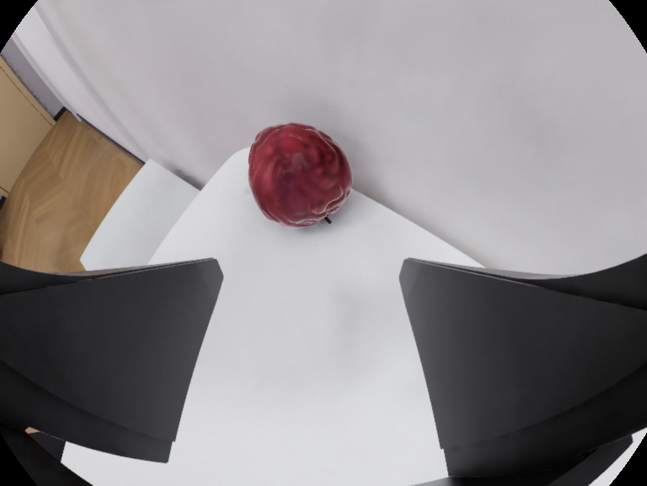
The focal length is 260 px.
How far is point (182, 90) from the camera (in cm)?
23.3
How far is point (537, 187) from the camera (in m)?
0.110
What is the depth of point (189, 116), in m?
0.284
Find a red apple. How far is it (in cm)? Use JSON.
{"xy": [296, 174], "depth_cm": 13.9}
